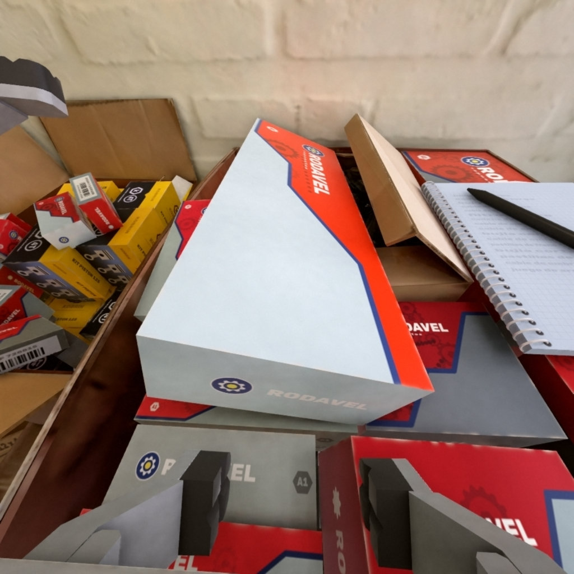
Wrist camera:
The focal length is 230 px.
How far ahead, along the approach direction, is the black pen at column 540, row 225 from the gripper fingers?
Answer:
Around 114 mm.
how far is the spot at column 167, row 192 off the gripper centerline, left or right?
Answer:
182 mm to the left.
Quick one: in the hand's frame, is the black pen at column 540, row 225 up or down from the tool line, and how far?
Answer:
132 mm up.
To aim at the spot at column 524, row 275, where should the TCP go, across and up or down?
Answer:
170 mm to the right and 84 mm up.
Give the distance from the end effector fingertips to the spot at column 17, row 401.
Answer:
Around 218 mm.
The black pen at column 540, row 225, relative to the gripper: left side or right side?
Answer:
Right.
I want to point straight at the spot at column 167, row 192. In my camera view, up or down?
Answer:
Up.
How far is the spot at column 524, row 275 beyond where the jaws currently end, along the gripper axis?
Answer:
Around 91 mm.
